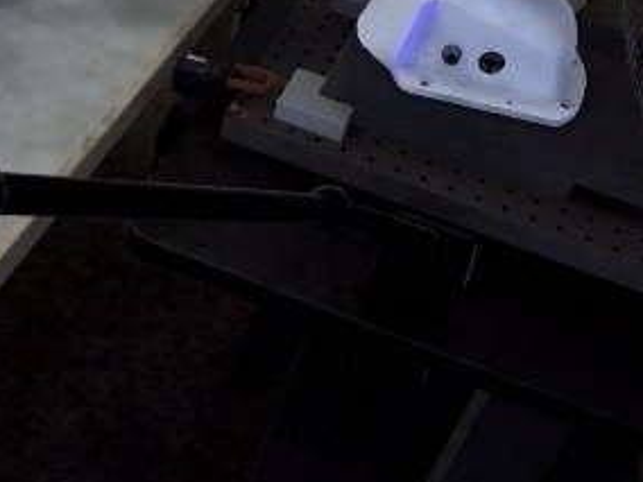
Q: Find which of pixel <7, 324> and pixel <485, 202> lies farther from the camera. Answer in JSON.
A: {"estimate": "pixel <7, 324>"}
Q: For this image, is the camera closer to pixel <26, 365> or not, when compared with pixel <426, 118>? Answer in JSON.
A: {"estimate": false}
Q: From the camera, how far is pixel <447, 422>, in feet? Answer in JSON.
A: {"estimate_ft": 4.3}
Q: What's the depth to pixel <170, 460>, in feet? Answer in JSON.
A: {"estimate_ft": 4.8}
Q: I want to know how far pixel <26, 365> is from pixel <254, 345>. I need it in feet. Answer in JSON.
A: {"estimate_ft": 1.2}
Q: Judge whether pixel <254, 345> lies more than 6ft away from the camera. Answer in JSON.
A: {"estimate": false}
